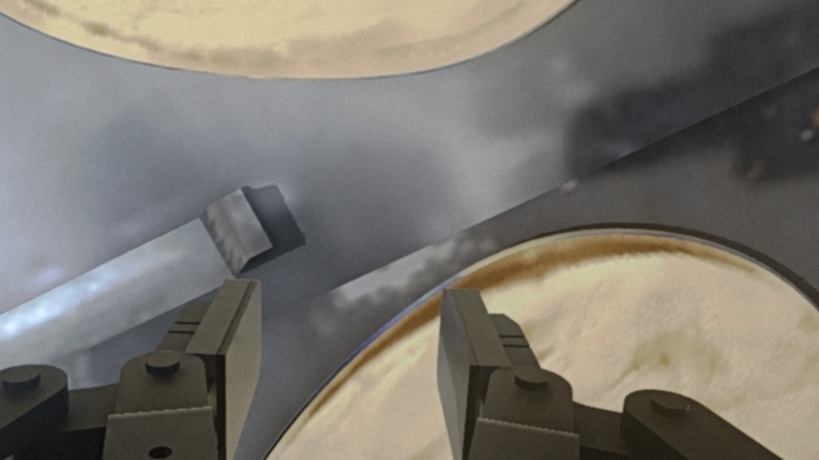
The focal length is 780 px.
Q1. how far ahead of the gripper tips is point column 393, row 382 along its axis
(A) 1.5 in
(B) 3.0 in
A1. B

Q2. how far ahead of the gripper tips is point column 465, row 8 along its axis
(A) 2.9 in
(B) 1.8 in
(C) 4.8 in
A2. A

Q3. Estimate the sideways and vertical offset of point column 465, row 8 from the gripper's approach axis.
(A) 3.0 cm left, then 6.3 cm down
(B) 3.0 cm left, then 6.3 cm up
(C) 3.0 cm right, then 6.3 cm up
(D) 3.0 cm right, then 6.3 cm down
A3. C

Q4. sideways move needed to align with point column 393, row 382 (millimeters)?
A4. 12 mm right

